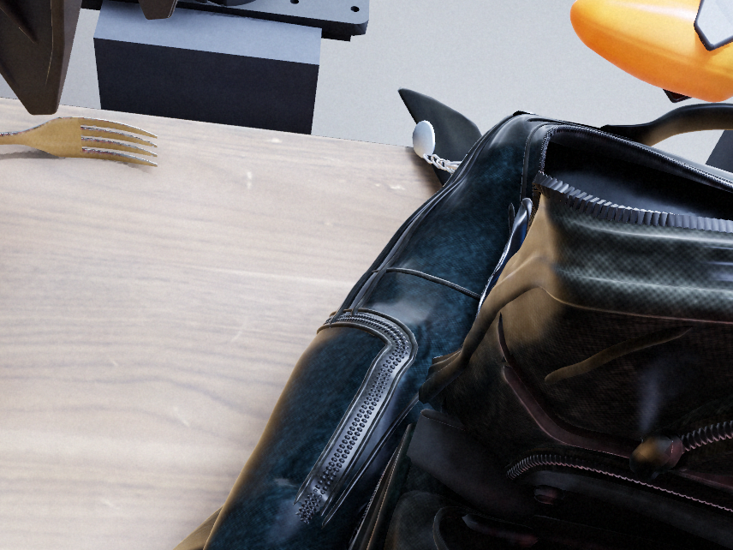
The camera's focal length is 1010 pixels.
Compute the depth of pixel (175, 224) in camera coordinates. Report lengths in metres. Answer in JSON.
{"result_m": 0.553}
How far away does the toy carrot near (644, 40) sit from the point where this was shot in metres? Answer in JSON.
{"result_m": 0.376}
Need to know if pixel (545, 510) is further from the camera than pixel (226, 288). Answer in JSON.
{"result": false}
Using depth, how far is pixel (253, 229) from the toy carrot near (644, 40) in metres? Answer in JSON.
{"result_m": 0.253}
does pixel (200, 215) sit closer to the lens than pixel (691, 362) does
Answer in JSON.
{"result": false}
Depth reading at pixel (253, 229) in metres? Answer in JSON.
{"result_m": 0.558}
